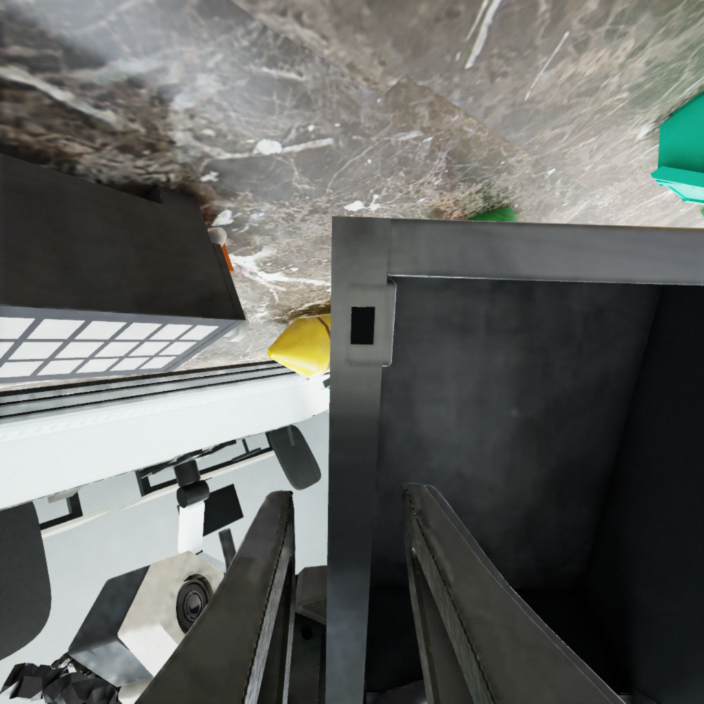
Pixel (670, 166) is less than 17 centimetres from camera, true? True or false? false
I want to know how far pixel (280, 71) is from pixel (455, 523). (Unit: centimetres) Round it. ~13 centimetres
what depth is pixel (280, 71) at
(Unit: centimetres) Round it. ~11 centimetres
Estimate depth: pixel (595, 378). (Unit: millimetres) ~148 millimetres
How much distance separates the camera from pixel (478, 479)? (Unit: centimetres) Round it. ~16 centimetres
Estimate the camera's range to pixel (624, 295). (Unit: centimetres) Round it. ~14 centimetres
